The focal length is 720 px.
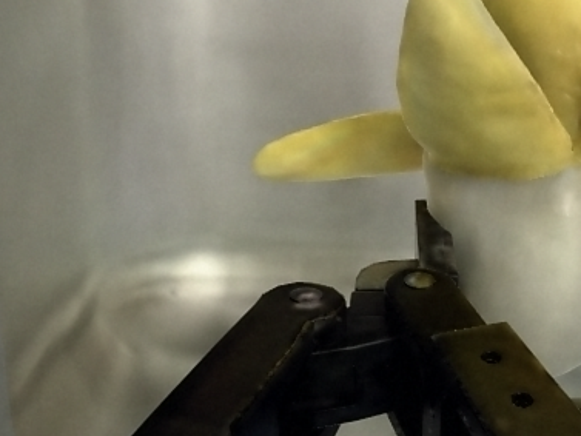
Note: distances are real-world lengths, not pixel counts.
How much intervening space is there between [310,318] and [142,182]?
21.8 cm

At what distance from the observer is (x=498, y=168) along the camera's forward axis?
13.4 cm

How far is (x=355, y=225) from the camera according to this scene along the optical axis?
33.3 cm

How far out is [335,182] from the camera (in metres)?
0.326

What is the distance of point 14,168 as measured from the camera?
22.6 cm

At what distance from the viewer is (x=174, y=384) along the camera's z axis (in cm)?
30.7

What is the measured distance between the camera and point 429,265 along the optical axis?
13.2cm

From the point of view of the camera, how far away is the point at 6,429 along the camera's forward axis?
0.208 m

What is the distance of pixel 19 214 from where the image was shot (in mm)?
232

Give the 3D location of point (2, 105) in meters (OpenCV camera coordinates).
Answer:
(-0.078, -0.032, 0.215)

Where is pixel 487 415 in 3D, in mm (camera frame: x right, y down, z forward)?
(23, 23, 83)

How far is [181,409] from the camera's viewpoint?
95 mm

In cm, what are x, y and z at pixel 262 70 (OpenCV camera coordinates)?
(-1.0, -6.4, 31.0)
